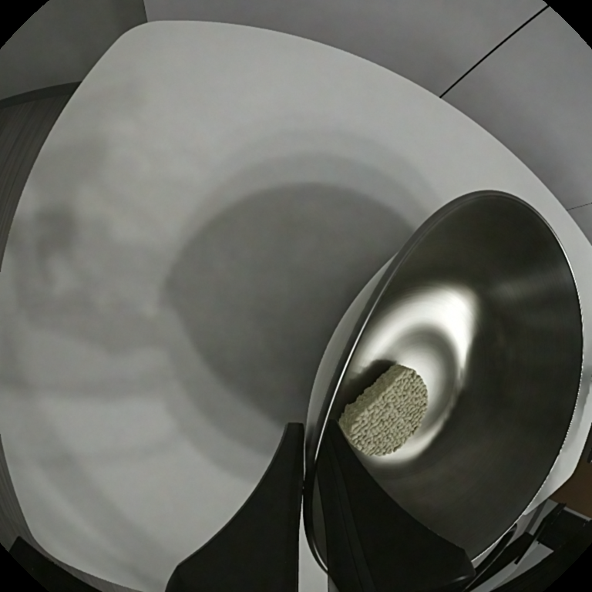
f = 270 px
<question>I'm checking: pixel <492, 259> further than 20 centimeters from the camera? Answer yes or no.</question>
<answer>no</answer>
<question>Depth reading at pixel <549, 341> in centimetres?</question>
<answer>about 13.6 centimeters</answer>
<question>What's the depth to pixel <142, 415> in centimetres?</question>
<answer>about 14.0 centimeters</answer>
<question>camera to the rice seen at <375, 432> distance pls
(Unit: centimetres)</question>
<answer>about 14.1 centimeters</answer>
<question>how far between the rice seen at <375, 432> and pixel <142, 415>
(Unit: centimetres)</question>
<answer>about 14.7 centimeters</answer>
